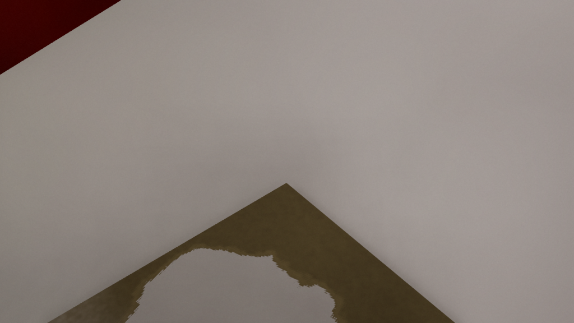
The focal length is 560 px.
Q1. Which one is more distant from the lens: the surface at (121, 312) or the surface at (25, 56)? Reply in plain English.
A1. My answer is the surface at (25, 56).

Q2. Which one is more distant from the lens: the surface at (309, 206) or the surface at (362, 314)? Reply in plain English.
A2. My answer is the surface at (309, 206).

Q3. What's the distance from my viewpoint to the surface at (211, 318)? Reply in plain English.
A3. About 0.207 m from the camera.

